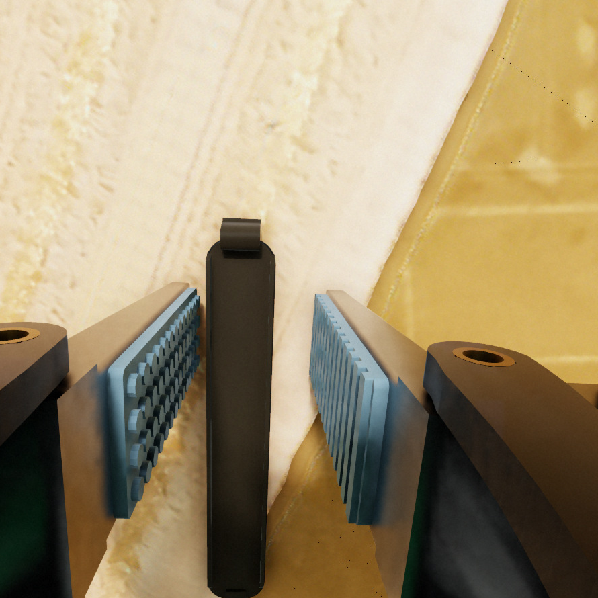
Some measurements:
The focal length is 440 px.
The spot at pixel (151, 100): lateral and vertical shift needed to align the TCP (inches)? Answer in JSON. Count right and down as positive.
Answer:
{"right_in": -0.9, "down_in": -2.2}
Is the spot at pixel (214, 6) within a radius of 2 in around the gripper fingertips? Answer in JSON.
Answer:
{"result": false}
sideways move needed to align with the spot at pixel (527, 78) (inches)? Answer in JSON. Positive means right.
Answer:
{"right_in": 2.7}
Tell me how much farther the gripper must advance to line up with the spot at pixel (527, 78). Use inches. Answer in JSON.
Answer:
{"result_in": 0.4}
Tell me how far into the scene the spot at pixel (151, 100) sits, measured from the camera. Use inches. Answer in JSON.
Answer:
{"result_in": 4.1}
